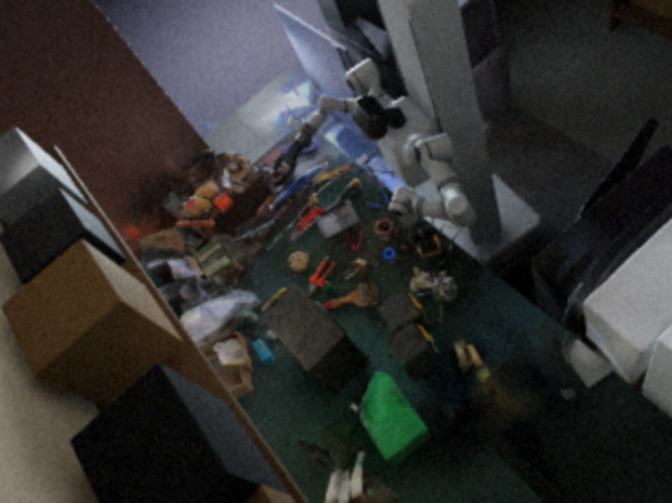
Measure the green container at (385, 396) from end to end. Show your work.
Physical size ≈ 23.7 cm
Edges: (367, 389), (411, 451)
Apparent size = √((411 − 367)² + (451 − 389)²) = 76 px
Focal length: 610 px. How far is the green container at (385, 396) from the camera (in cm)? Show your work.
Distance = focal length × physical size / apparent size = 610 × 23.7 / 76 = 190.2 cm
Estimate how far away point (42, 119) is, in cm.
207.6
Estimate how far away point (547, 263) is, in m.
2.160
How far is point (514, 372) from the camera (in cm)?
192.3
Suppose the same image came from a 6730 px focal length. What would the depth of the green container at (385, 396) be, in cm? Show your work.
Distance = focal length × physical size / apparent size = 6730 × 23.7 / 76 = 2098.7 cm
